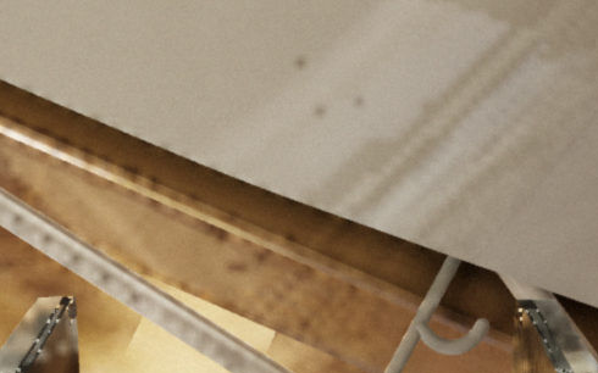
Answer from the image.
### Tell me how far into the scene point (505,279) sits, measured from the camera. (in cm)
25.4

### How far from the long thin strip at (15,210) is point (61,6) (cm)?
5.1

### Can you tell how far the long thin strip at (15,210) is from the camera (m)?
0.257

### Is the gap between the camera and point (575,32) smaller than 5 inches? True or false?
false

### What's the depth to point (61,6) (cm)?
26.8

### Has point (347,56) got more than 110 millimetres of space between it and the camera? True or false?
true

